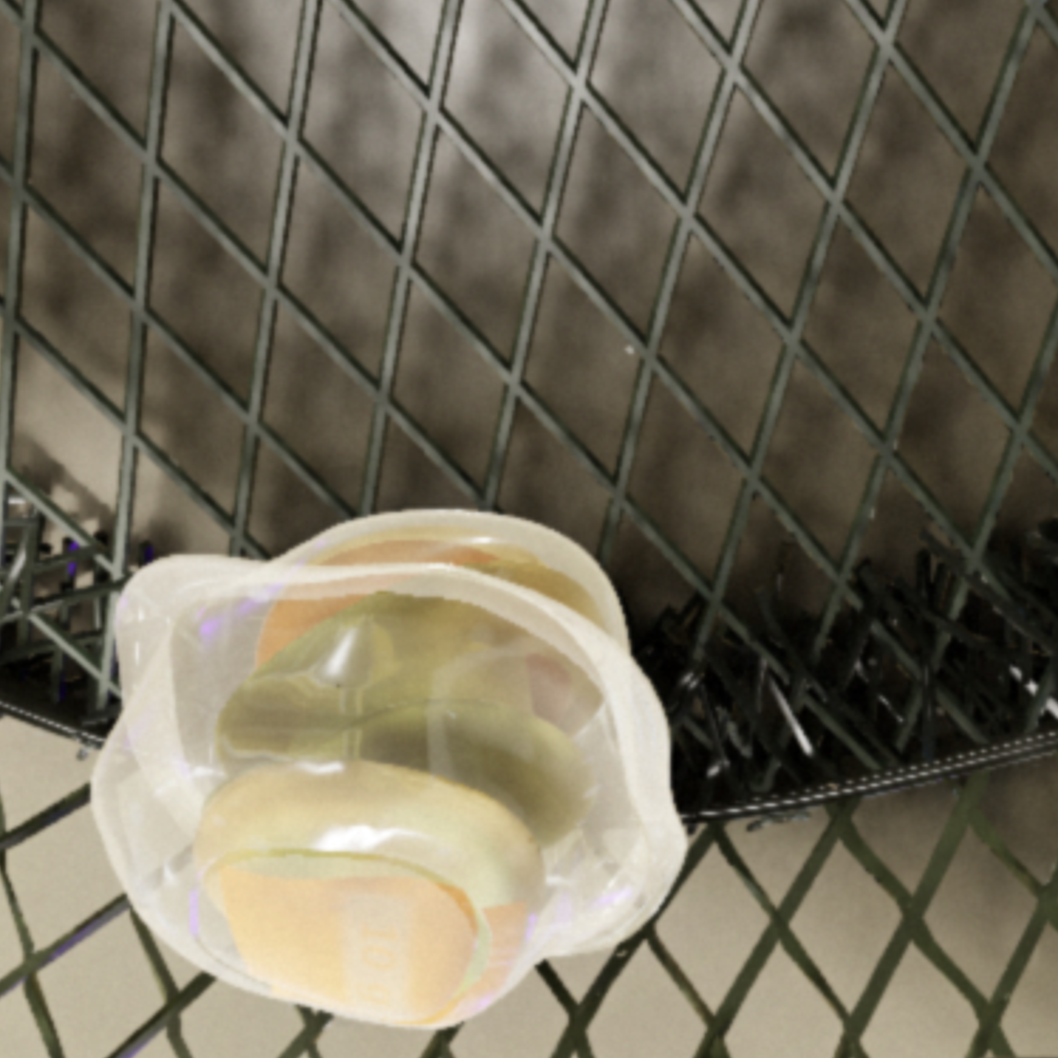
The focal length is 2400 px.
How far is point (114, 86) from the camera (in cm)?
15.5
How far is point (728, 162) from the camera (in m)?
0.156
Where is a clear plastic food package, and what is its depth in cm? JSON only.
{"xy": [499, 773], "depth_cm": 15.3}
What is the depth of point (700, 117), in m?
0.154
